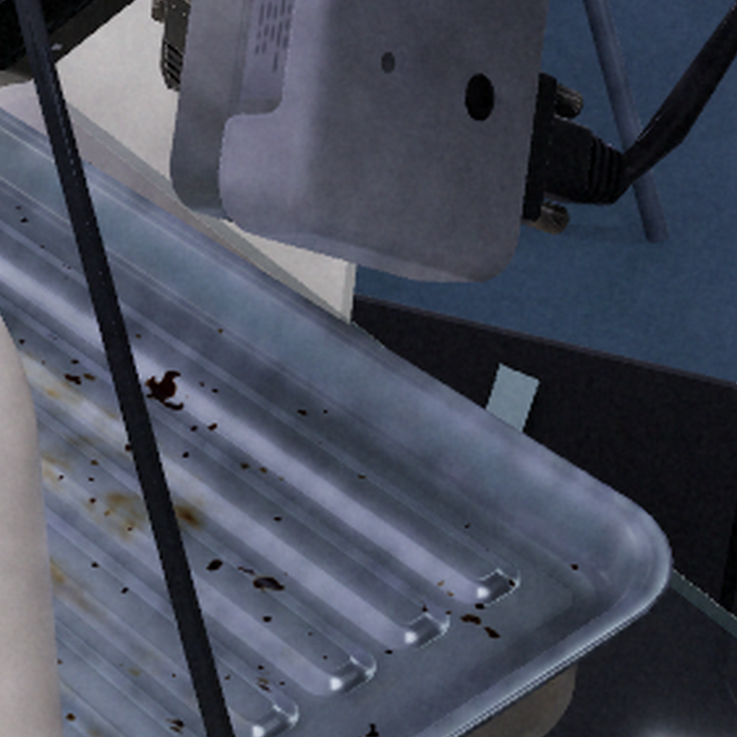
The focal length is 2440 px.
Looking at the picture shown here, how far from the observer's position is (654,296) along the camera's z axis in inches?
73.64

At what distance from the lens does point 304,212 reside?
31.4 centimetres

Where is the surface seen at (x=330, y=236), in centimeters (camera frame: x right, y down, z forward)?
(-0.5, -1.7, 31.9)

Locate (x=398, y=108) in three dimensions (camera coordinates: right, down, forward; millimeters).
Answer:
(4, -35, 326)

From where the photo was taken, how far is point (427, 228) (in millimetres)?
332

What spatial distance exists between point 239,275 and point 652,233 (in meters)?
1.595

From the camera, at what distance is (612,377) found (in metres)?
1.659

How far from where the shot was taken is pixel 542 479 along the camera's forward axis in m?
0.313

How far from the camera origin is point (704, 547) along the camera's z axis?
1518 mm

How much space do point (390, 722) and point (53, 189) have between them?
12.7cm

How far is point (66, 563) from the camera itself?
308mm

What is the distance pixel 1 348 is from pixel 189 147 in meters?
0.154

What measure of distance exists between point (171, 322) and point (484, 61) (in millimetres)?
59

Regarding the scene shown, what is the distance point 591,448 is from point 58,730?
1.408m

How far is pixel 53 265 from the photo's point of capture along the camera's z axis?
1.196ft

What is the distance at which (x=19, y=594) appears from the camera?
0.612ft

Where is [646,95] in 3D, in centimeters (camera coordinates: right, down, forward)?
(23.8, -23.4, 211.7)
